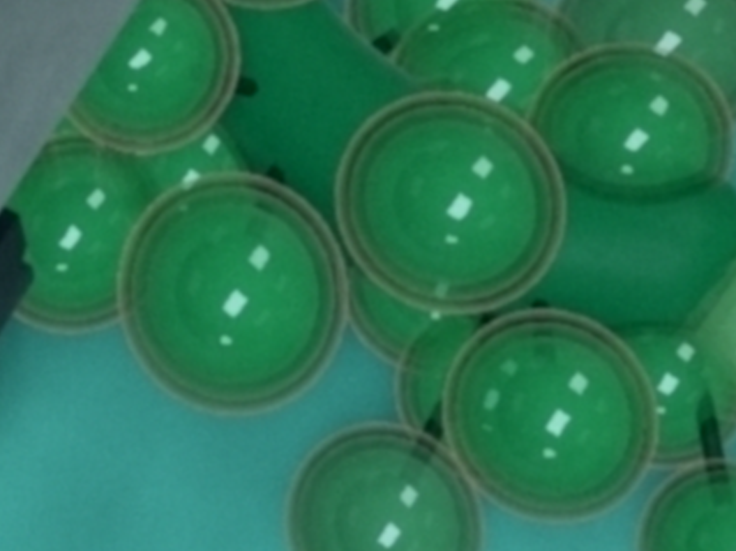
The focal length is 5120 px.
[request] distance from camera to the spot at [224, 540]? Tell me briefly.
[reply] Approximately 45.1 cm.
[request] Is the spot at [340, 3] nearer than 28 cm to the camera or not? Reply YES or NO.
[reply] NO
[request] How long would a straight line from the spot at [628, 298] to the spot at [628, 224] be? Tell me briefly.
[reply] About 0.6 cm apart.
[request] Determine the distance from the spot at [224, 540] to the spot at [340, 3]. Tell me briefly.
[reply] The distance is about 5.3 cm.
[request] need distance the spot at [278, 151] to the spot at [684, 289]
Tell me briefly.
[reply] Straight line: 3.7 cm.
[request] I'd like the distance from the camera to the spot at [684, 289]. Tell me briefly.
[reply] Roughly 43.2 cm from the viewpoint.
